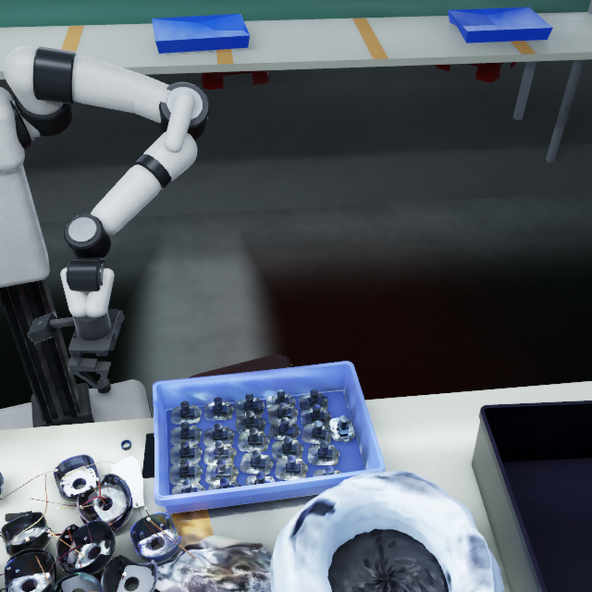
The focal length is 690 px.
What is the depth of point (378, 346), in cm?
255.1
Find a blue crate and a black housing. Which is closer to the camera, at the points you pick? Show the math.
Blue crate: at (368, 452), depth: about 124.2 cm
Black housing: at (90, 560), depth: about 107.2 cm
Depths: 107.2 < 124.2
Closer: black housing
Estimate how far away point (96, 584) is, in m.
1.018
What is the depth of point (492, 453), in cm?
111.4
